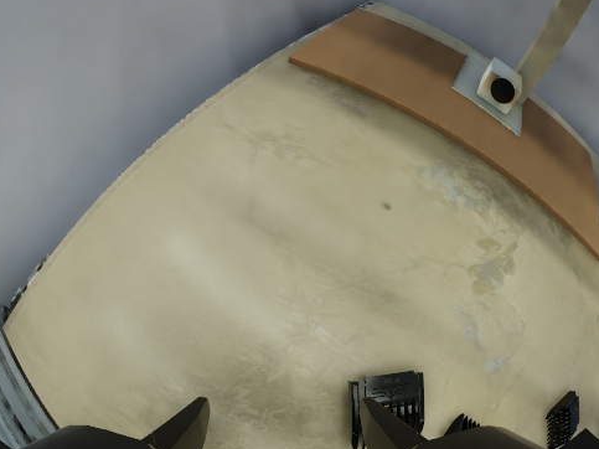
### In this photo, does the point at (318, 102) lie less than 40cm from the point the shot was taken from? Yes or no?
yes

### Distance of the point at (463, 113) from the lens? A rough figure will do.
25cm

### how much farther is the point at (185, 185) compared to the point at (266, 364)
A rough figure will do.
5cm

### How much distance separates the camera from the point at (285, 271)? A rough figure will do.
18cm

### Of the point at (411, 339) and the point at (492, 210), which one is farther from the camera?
the point at (492, 210)

